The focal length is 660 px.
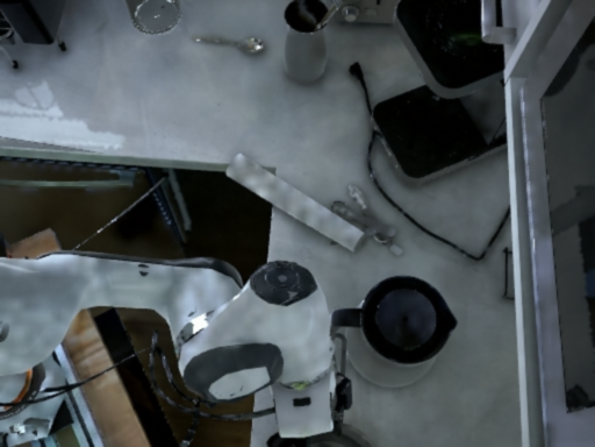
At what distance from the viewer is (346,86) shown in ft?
4.371

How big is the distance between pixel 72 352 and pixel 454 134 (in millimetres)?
849

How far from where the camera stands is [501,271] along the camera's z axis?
1193 mm

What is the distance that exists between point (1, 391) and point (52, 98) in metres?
0.594

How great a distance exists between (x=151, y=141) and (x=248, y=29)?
318mm

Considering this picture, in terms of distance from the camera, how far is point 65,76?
52.50 inches

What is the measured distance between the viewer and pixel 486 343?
1.144 metres

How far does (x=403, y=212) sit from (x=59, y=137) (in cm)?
67.1

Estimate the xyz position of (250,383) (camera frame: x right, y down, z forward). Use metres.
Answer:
(-0.051, 0.173, 0.721)

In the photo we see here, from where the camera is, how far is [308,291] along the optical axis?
2.322 ft

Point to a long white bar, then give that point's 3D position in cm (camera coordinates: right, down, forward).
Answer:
(332, 227), at (6.2, 0.7, 116.8)

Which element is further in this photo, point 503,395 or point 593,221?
point 503,395

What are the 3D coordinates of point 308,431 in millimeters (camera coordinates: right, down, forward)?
(13, 236, 754)

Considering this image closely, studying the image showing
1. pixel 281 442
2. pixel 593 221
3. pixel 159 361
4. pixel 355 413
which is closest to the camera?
pixel 593 221

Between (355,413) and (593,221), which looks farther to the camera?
(355,413)

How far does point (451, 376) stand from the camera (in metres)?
1.123

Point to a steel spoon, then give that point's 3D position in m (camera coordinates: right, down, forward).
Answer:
(248, 44), at (-0.101, -0.366, 1.363)

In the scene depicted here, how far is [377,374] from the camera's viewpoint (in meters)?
1.052

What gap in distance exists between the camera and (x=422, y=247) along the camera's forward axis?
1208 millimetres
